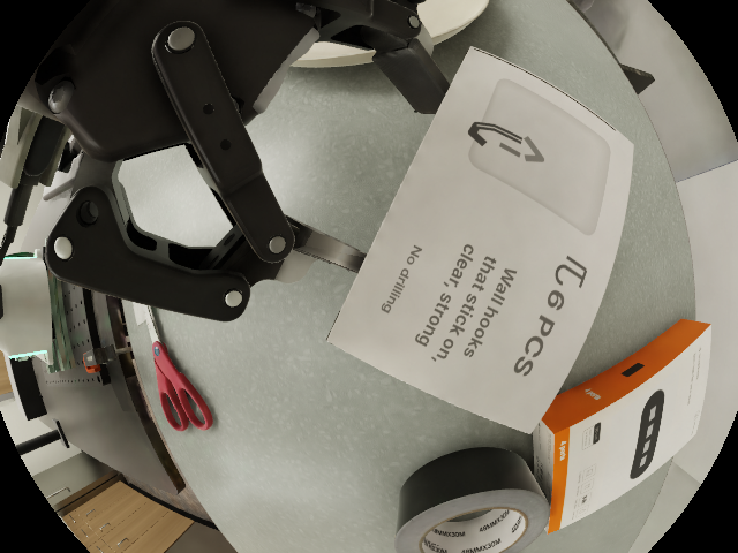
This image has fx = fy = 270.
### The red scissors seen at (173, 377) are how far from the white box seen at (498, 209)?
About 27.5 cm.

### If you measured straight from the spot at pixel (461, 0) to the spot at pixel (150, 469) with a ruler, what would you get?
About 65.2 cm.

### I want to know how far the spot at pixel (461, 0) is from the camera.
About 15.0 cm.

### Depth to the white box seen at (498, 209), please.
About 7.8 cm.

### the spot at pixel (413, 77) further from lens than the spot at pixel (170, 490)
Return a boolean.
False

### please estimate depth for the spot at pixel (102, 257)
About 3.9 cm.

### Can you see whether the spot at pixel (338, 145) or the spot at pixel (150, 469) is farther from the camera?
The spot at pixel (150, 469).

